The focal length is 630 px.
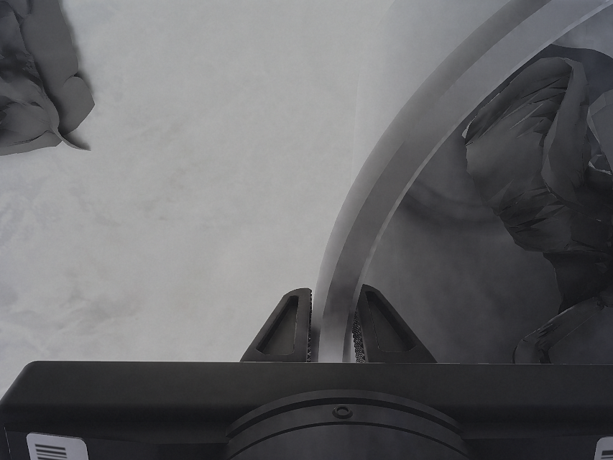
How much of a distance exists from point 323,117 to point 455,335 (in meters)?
0.364

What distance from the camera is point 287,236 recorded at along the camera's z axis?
69.3 centimetres

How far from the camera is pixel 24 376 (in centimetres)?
10.7

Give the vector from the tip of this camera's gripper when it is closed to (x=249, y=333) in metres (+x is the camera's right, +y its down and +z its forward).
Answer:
(-0.076, 0.102, 0.564)

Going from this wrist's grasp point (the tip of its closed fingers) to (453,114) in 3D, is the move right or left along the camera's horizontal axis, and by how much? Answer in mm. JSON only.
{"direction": "right", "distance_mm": 23}

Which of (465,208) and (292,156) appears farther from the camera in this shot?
(292,156)

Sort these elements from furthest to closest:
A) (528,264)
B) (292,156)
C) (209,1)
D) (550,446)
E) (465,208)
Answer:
(292,156) → (209,1) → (465,208) → (528,264) → (550,446)

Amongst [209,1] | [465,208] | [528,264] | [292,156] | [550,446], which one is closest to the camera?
[550,446]

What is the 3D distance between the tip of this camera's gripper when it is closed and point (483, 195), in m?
0.162

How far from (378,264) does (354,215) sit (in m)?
0.152

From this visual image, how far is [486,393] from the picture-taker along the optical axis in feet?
0.335

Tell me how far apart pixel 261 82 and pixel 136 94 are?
0.123 metres

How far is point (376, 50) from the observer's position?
0.305 m

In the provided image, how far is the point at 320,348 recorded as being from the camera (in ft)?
0.528

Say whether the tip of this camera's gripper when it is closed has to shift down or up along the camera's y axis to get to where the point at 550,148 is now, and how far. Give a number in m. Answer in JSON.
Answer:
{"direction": "up", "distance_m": 0.056}

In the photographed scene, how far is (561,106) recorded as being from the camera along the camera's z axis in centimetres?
26.7

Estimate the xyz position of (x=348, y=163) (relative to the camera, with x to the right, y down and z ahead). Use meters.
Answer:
(0.043, -0.069, 0.653)

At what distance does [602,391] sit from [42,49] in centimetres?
60.9

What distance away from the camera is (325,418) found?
0.090 metres

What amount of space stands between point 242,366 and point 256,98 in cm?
53.6

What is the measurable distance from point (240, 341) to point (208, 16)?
1.228 feet

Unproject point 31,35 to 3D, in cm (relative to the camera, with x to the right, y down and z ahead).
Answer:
(-25.5, -18.1, 59.4)

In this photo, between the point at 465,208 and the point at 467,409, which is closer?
the point at 467,409

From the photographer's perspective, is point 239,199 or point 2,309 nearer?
point 239,199

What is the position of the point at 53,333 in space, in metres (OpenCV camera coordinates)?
(-0.301, 0.123, 0.760)

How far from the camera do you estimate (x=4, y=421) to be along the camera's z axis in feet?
0.326

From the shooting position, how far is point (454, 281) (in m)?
0.352
